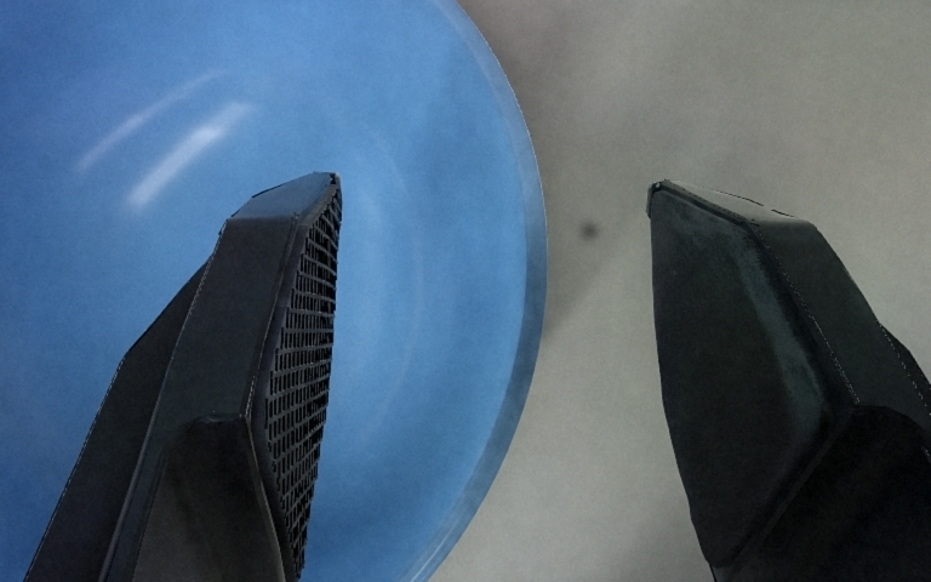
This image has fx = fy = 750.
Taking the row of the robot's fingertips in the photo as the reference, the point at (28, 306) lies below it.
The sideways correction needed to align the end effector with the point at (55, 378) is 9.0 cm left.
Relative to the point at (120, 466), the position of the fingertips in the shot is higher.
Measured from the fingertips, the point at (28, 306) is 11.3 cm away.
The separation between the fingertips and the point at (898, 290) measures 9.4 cm.
